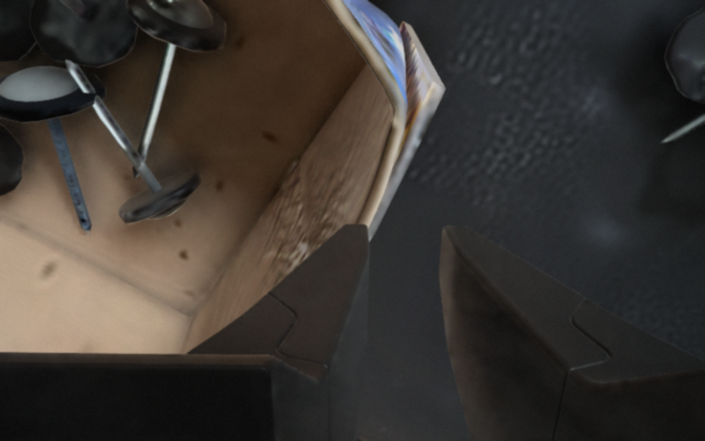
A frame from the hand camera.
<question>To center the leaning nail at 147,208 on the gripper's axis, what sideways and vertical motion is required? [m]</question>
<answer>left 0.07 meters; down 0.02 meters</answer>
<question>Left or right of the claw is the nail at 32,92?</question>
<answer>left</answer>
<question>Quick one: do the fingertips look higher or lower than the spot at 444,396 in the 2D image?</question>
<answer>higher</answer>
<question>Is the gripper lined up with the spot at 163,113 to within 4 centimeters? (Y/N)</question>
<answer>N</answer>
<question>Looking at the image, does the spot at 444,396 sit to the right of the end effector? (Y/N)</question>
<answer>Y</answer>
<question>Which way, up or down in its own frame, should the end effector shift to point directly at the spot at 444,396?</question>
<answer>down</answer>
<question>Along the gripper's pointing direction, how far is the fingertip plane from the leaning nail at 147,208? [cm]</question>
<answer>6 centimeters</answer>
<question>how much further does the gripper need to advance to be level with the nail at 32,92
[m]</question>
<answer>0.07 meters</answer>
